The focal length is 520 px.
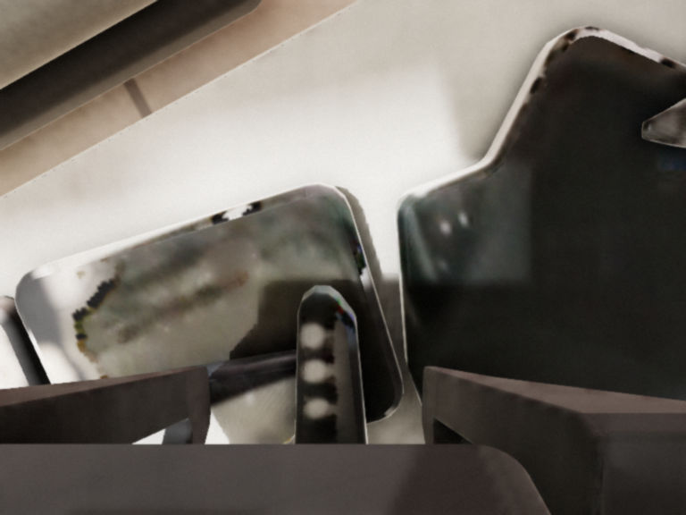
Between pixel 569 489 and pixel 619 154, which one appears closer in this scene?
pixel 569 489

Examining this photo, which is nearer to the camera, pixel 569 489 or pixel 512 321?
pixel 569 489

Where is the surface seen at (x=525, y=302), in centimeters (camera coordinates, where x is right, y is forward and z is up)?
(4.6, 12.9, -1.1)

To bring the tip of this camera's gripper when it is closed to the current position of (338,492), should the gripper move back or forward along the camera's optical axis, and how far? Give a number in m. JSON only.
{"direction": "back", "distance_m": 0.084}

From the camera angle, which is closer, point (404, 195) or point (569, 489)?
point (569, 489)

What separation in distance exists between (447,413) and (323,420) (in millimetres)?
34

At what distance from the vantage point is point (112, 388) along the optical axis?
2.95 inches

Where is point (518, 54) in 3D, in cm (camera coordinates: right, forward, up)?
(4.3, 12.7, 5.0)

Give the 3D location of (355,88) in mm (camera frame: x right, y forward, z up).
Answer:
(3, 129, 42)

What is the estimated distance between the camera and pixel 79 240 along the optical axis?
0.455 ft

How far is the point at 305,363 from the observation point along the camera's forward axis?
0.116m

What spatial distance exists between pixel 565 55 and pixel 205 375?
109mm

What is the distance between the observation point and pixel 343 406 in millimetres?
118

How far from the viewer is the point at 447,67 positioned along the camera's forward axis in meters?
0.128

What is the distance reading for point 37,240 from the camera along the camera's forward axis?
0.139 meters

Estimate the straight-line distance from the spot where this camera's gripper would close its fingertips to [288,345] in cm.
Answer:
1.6

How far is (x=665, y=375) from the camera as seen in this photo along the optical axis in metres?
0.133

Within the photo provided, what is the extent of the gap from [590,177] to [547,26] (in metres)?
0.038

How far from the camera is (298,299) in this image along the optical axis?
13.1 cm

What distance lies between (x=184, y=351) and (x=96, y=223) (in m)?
0.042

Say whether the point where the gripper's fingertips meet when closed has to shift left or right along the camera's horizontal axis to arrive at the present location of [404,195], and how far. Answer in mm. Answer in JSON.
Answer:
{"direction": "right", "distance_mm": 22}

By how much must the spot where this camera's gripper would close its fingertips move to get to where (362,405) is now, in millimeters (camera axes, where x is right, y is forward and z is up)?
(11, -5, -2)

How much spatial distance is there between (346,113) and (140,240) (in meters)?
0.060

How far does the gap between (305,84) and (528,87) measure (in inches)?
2.11

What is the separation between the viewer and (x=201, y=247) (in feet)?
0.420
